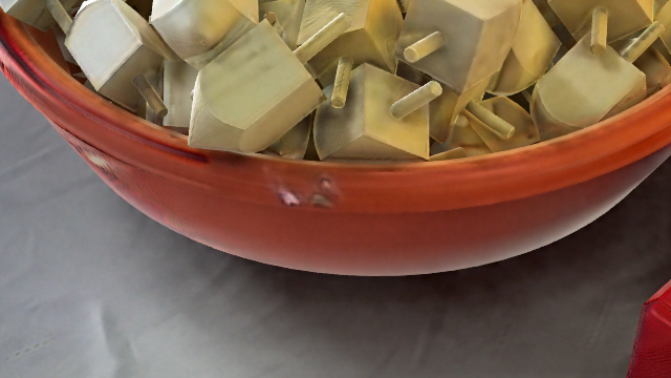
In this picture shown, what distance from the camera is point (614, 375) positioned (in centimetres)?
90.7

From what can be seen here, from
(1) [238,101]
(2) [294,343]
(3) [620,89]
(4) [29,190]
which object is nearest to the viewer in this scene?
(1) [238,101]

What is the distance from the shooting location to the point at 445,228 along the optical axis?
33.46 inches

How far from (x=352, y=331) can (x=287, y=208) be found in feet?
0.353

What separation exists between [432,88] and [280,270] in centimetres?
18.3

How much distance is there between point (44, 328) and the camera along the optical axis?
0.920m

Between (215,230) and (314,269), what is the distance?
5.1cm

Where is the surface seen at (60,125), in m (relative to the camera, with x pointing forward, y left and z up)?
(0.858, 0.124, 0.029)

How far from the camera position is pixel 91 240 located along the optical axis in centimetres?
96.6

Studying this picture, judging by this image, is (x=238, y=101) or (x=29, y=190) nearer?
(x=238, y=101)

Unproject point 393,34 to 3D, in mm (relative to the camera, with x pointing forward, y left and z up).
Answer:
(848, -26, 69)

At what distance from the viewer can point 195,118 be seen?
0.809 meters

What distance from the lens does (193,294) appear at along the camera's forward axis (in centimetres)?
93.9

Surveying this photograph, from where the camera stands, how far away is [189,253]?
37.84 inches

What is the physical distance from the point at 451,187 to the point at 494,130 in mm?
48

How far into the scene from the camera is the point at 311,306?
93.6 centimetres

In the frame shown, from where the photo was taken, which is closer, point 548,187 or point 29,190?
point 548,187
